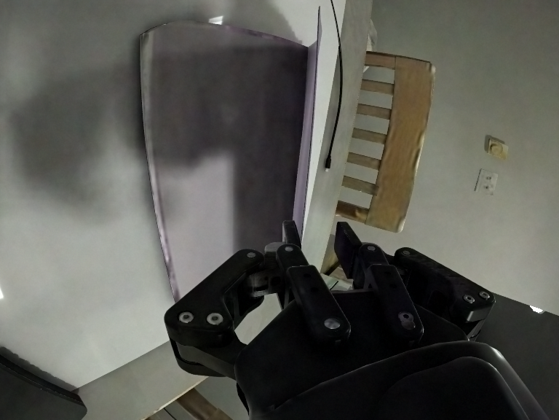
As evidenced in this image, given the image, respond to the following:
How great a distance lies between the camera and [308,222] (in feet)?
1.443

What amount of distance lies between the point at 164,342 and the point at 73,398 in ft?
0.360

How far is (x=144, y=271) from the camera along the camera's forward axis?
18.5 cm

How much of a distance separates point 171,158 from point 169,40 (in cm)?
7.9

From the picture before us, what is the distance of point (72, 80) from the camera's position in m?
0.101

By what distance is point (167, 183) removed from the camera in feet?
0.555

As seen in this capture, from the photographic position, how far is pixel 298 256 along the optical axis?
120 millimetres

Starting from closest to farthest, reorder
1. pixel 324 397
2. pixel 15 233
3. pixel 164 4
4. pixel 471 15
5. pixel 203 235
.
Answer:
pixel 324 397
pixel 15 233
pixel 164 4
pixel 203 235
pixel 471 15

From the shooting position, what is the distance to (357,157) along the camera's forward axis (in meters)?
0.609

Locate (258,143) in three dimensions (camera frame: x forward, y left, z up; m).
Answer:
(0.230, 0.019, 0.060)

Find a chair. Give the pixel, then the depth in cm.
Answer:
(393,181), 59.5 cm

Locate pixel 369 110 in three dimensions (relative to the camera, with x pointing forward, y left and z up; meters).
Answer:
(0.569, -0.213, 0.235)

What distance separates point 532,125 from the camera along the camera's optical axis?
2.585ft

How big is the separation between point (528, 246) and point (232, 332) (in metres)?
1.487

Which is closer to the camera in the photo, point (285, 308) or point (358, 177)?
point (285, 308)

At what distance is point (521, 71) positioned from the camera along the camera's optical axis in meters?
0.755

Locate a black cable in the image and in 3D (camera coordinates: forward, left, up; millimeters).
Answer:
(329,157), at (417, -81, 84)

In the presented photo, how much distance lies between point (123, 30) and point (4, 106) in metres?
0.081

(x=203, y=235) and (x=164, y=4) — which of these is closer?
(x=164, y=4)
